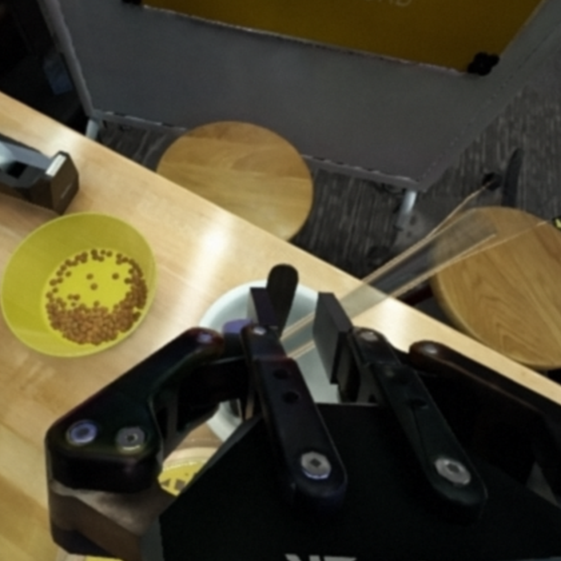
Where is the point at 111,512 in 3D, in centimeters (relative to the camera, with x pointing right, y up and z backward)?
(-3.2, -4.3, -7.1)

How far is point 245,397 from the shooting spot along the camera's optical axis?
126 millimetres

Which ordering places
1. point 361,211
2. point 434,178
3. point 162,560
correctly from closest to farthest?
point 162,560
point 434,178
point 361,211

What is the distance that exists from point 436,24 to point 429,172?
491 mm

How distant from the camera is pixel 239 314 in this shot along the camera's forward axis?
0.757ft

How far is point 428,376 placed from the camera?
0.126 metres

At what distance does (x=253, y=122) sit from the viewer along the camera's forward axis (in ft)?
3.840

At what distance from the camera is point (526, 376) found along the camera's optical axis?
37.5 cm

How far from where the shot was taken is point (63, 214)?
342mm

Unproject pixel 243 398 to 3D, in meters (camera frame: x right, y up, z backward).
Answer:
(-0.013, -0.038, -0.127)

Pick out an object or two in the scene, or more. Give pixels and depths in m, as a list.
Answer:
- lentils (111,334): 0.308 m
- yellow bowl (31,327): 0.281 m

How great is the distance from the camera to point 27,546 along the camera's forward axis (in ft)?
0.844

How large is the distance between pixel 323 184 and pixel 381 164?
1.175 ft

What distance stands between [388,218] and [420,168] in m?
0.347

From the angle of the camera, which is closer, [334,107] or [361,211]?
[334,107]

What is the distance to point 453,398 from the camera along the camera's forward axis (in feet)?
0.428

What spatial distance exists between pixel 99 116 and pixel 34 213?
3.681 ft

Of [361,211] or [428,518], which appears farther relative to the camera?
[361,211]
